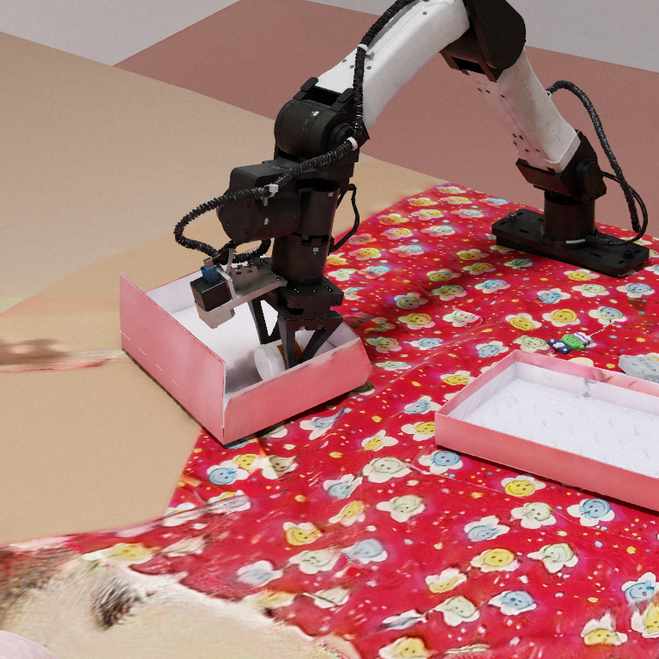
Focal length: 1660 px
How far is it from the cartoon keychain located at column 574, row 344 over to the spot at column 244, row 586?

Around 0.53 m

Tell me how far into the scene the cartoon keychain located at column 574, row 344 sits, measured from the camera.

Around 1.84 m

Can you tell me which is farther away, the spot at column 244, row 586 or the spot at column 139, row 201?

The spot at column 139, row 201

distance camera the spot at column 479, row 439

Around 1.62 m

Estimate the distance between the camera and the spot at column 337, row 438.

Around 1.68 m

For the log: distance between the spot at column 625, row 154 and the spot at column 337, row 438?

Around 1.79 m

